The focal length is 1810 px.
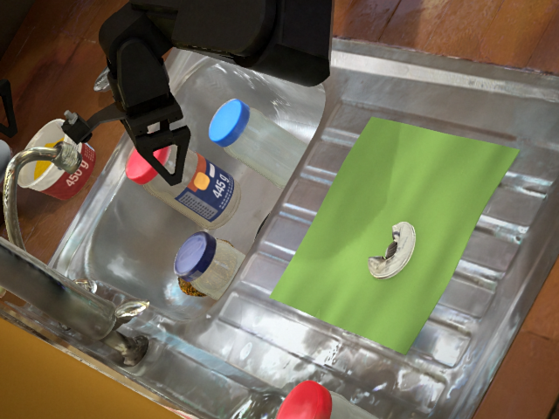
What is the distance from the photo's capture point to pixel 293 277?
2120 mm

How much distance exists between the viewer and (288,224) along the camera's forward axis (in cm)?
220.0

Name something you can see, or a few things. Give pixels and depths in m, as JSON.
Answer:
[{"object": "green cloth", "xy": [439, 188], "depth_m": 1.991}, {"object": "chrome gooseneck tap", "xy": [59, 156], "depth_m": 2.302}, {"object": "grey metallic cylinder", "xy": [48, 285], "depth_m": 2.181}, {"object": "labelled jar", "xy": [211, 202], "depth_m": 2.237}, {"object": "broken white ring", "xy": [404, 240], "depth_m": 1.982}]

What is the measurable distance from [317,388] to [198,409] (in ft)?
1.39

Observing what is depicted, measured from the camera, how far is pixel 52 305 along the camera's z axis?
2.19 m

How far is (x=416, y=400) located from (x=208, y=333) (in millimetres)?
430

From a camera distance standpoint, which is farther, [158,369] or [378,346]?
[158,369]

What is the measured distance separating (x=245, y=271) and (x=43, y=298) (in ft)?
0.82

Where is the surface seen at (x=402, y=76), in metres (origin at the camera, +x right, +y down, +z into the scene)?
(0.147, -0.160, 2.165)

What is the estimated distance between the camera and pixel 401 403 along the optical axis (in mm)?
1863

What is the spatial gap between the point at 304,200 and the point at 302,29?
361 millimetres

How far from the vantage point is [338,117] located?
223.5 centimetres

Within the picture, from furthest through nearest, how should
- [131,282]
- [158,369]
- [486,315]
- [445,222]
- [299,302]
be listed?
1. [131,282]
2. [158,369]
3. [299,302]
4. [445,222]
5. [486,315]

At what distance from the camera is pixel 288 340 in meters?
2.08

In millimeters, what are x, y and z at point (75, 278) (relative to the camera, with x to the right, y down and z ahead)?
(-287, 97, 2544)

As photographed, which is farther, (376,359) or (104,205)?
(104,205)

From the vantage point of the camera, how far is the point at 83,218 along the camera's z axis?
2.60 meters

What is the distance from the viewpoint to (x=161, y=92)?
214.7 cm
